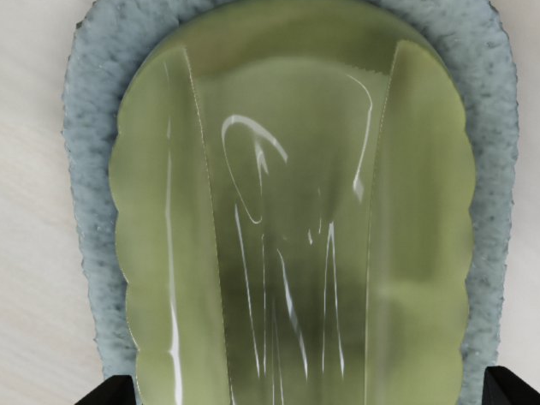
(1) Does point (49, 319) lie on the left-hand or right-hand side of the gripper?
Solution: Left
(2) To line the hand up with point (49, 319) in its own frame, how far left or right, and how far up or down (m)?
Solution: 0.058 m left / 0.021 m down
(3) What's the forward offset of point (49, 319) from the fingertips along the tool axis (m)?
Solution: 0.051 m
